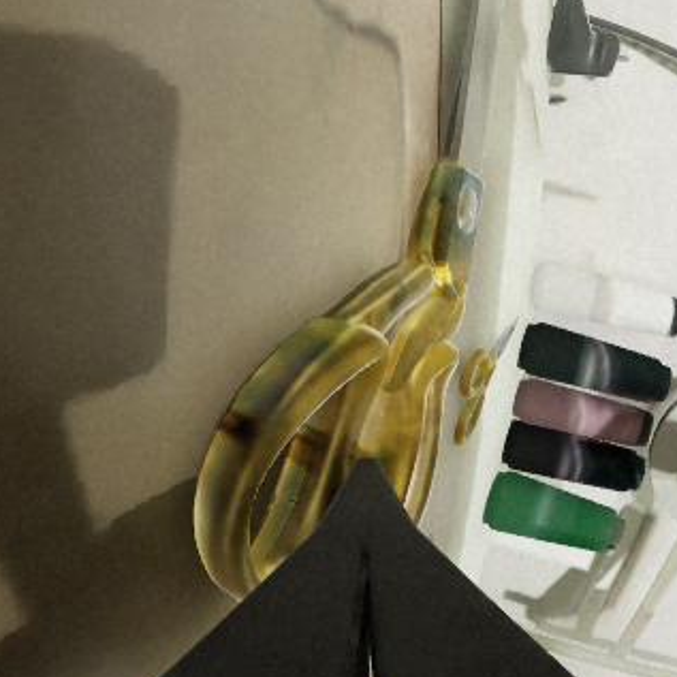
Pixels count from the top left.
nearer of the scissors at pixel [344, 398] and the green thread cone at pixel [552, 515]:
the scissors
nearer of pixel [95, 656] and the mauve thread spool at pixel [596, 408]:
pixel [95, 656]
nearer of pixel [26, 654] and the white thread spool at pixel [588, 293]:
pixel [26, 654]
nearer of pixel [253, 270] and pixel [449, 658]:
pixel [449, 658]
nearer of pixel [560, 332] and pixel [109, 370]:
pixel [109, 370]
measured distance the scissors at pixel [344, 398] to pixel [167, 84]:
2.8 inches
